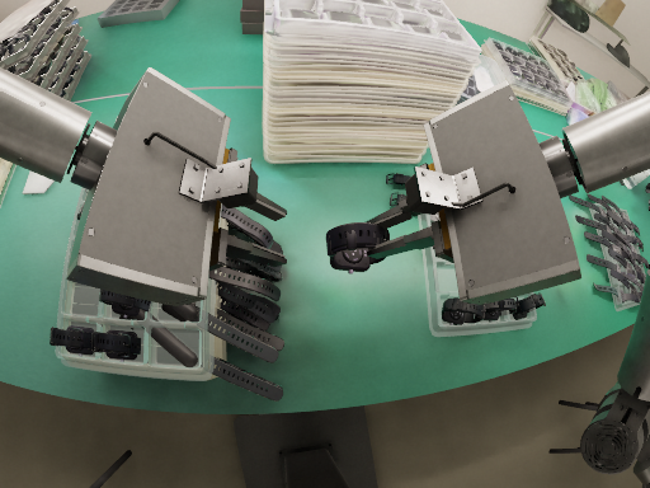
Which is the far one, the surface at (133, 172) or the buckled watch at pixel (354, 256)?
buckled watch at pixel (354, 256)
depth check: the surface at (630, 197) beyond the surface at (337, 294)? (yes/no)
Yes.
Nearer to camera: the surface at (328, 140), or the surface at (55, 149)?
surface at (55, 149)
What is the distance between the surface at (55, 149) and the buckled watch at pixel (354, 256), measured point to point (inches)?
10.8
I'm trying to tell which is farther from the camera, the surface at (401, 416) or the surface at (47, 109).
surface at (401, 416)
